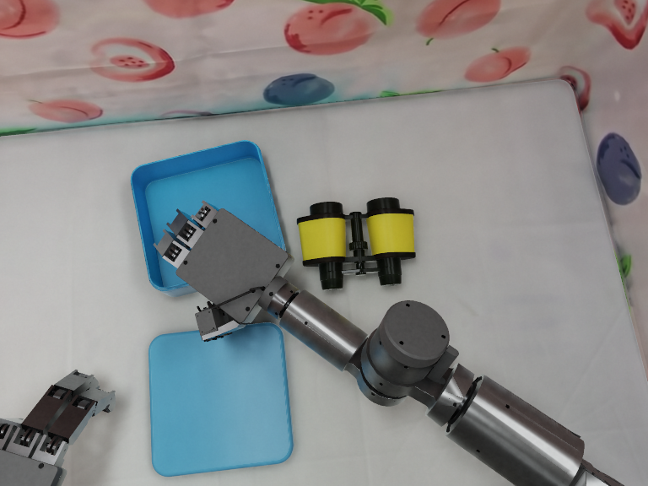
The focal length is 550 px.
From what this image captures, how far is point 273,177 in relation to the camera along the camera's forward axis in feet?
2.736

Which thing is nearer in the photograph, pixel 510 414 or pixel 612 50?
pixel 510 414

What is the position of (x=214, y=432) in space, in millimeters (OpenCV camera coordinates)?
(-145, 251, 728)

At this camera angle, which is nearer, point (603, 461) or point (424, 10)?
point (424, 10)

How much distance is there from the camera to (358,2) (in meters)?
0.598

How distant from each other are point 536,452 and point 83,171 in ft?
2.350

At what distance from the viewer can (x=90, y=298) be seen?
787 millimetres

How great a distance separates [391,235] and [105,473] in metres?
0.497

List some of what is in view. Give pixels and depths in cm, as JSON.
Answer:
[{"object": "blue case lid", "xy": [202, 426], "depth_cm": 73.0}]

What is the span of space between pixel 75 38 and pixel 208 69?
0.524 ft

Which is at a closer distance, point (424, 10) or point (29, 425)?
point (29, 425)

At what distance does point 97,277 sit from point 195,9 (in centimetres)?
41.2

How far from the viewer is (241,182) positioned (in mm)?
829

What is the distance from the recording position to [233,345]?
0.757 m

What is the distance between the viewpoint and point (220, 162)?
0.829m

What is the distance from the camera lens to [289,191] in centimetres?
82.9

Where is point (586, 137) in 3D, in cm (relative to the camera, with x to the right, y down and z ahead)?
(40.9, -16.5, 85.6)

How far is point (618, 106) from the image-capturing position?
74.7 cm
